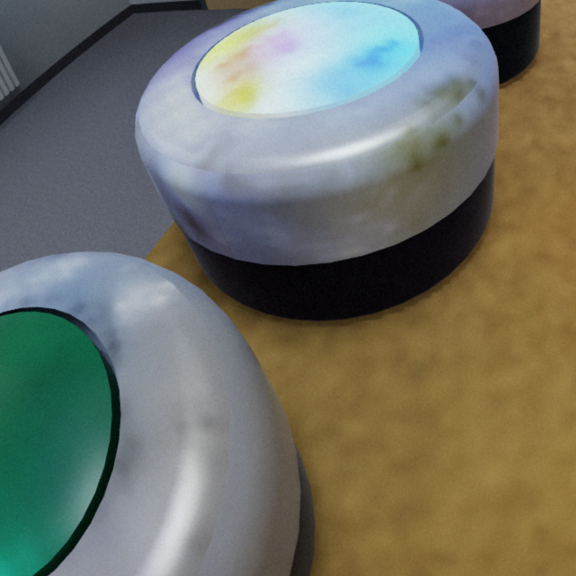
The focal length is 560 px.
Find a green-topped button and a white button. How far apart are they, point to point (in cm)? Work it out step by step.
Green-topped button: at (196, 565), depth ≈ 4.5 cm
White button: at (336, 205), depth ≈ 8.3 cm
Offset across the image ≈ 3.8 cm
Depth offset = 8.3 - 4.5 = 3.8 cm
Straight-line distance = sqrt(offset across the image^2 + depth offset^2) = sqrt(3.8^2 + 3.8^2) = 5.4 cm
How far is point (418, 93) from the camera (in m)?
0.087
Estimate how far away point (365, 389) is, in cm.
9.6
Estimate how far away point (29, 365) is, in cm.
5.8
